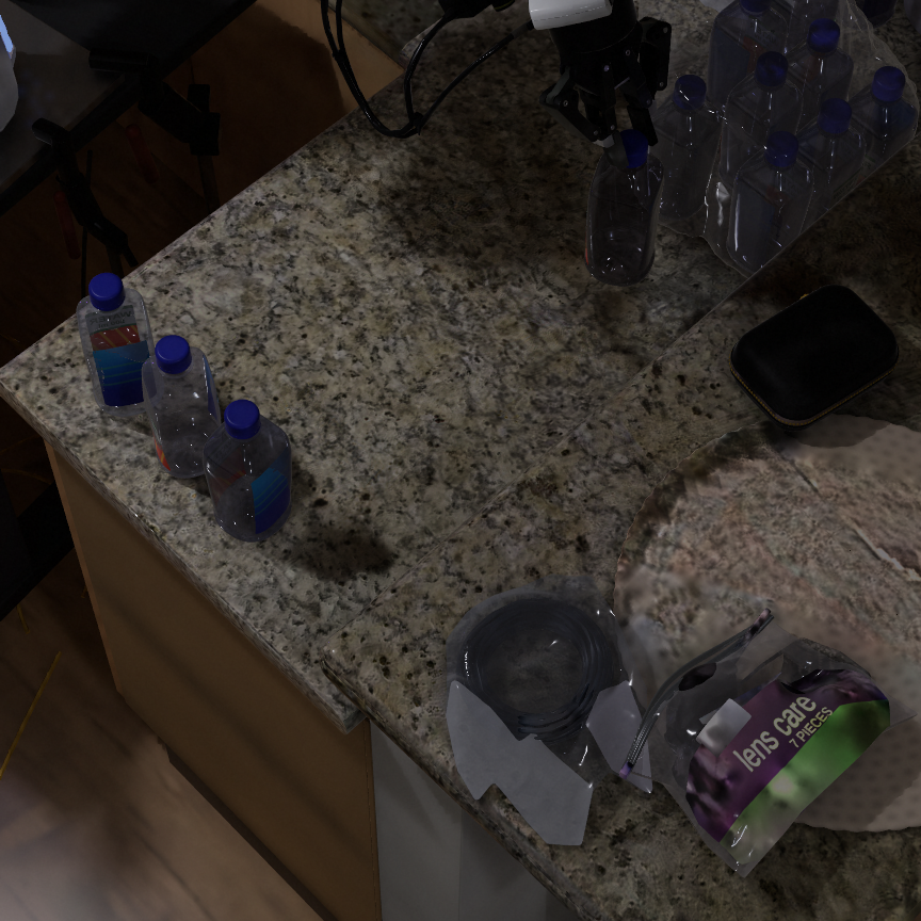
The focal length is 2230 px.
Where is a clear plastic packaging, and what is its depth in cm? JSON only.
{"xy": [577, 706], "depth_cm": 179.5}
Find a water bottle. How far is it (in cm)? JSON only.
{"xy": [237, 486], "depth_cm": 192.4}
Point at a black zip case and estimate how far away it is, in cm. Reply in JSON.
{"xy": [803, 375], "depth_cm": 193.5}
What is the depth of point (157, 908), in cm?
271.1
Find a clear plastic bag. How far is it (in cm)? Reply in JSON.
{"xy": [706, 737], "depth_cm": 174.7}
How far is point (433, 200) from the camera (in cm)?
223.8
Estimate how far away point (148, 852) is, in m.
2.748
